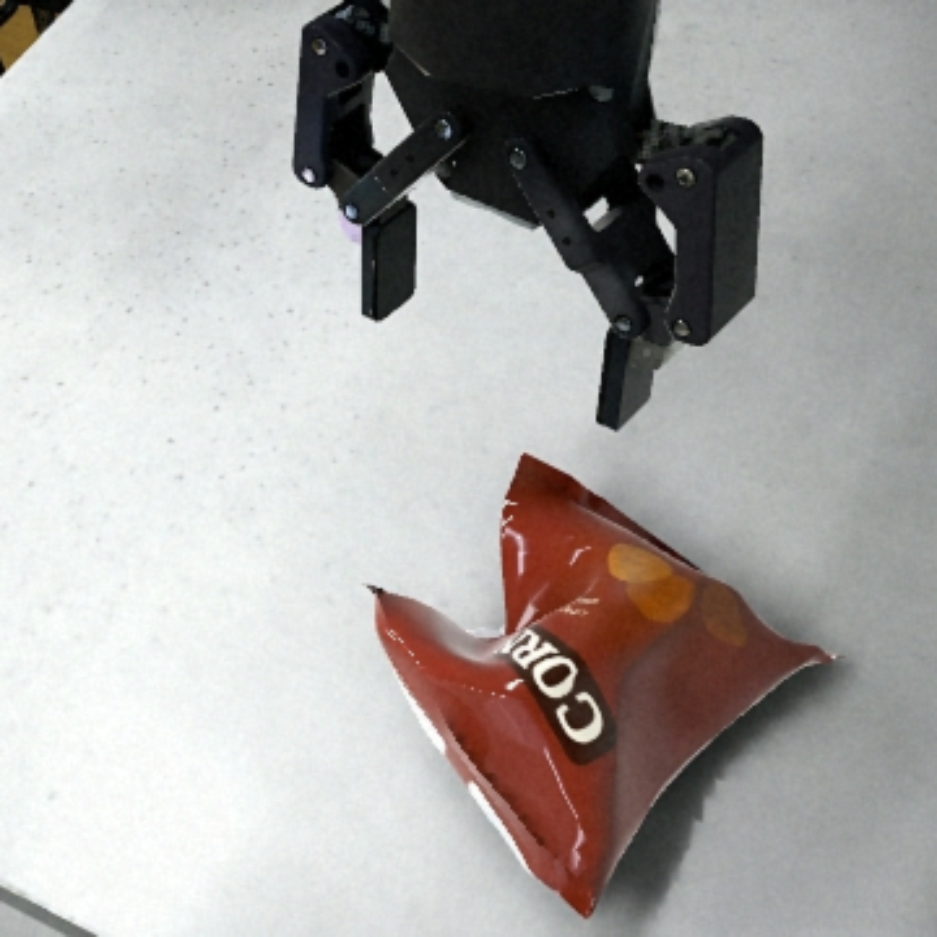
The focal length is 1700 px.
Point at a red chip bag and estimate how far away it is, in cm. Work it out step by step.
Location: (579, 654)
Edge pixels: (455, 770), (672, 549)
Apparent size = sqrt((672 - 455)^2 + (770 - 549)^2) = 310 px
Real size ≈ 10.9 cm
Depth = focal length * real size / apparent size = 1700 * 10.9 / 310 = 59.8 cm
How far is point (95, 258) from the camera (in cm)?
79.1
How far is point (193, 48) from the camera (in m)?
0.884
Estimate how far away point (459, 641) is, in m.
0.588
